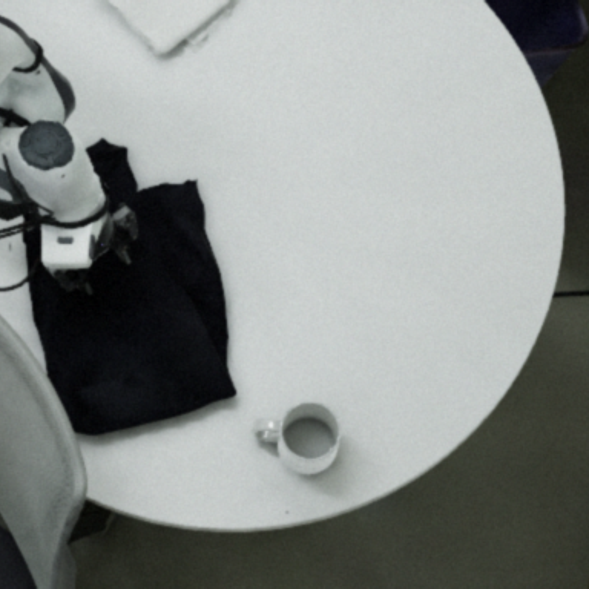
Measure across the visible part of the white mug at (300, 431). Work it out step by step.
Real size: about 9.3 cm
Opposite edges: (280, 455), (324, 405)
Apparent size = sqrt((324 - 280)^2 + (455 - 405)^2) = 67 px
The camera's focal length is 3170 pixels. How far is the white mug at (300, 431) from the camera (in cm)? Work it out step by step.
Depth = focal length * real size / apparent size = 3170 * 9.3 / 67 = 440.0 cm
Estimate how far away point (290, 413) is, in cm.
421.0
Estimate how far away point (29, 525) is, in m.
4.215
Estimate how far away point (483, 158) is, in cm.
438.1
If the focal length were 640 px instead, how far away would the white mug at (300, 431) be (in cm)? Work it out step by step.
Depth = focal length * real size / apparent size = 640 * 9.3 / 67 = 88.8 cm
